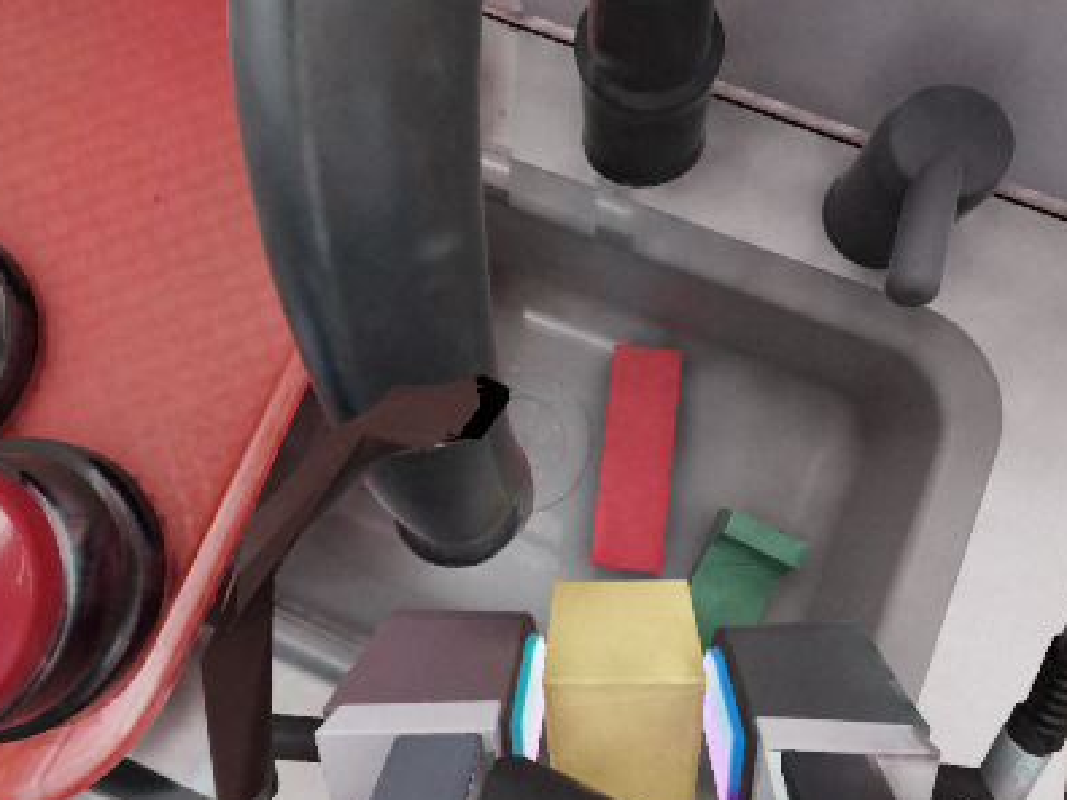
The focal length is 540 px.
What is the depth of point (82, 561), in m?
0.146
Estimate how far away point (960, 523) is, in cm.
16.6
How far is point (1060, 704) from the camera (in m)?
0.074
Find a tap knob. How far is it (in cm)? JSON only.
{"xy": [947, 125], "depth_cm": 14.0}
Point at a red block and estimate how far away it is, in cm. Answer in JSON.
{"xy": [634, 437], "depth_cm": 22.1}
